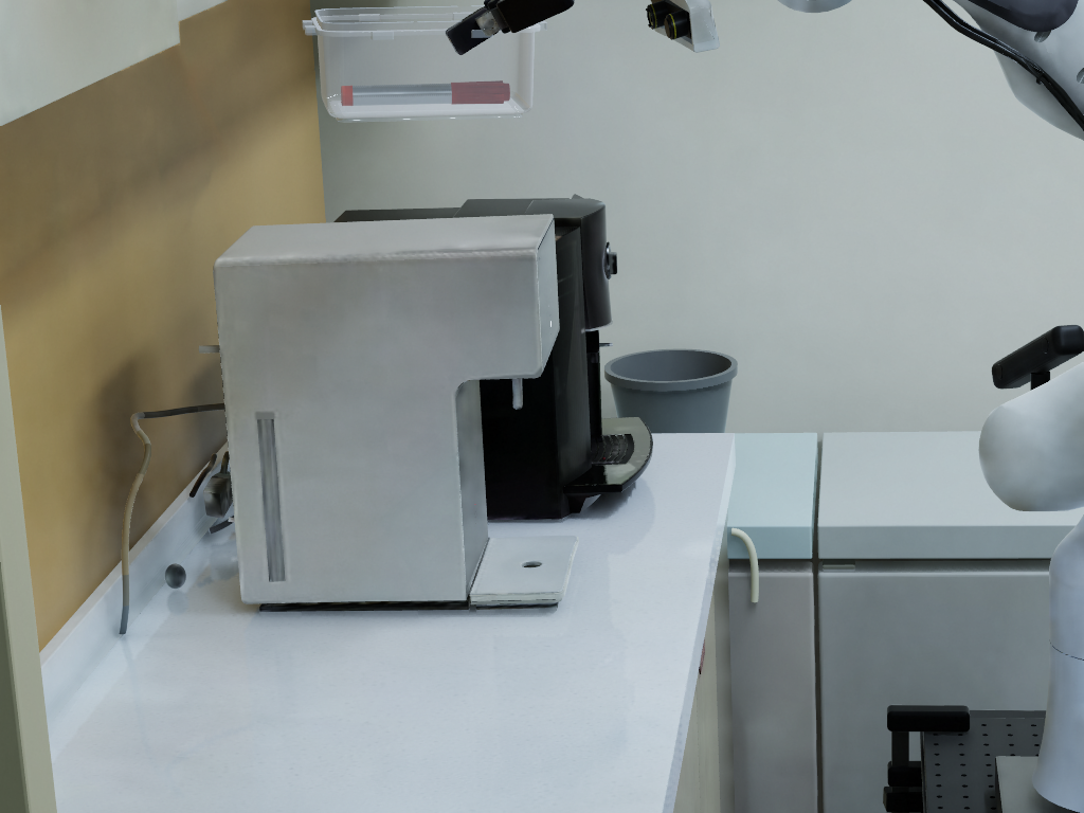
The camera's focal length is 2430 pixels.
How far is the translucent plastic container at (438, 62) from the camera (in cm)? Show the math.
True span ≈ 16.9 cm
Edges: (319, 65), (533, 60)
Span in pixels = sqrt((533 - 319)^2 + (65 - 60)^2) = 214 px
Depth = focal length * true span / span in pixels = 2430 * 16.9 / 214 = 191.9 cm
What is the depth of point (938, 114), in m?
3.447
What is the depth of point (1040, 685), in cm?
319.4
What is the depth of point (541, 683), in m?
2.346
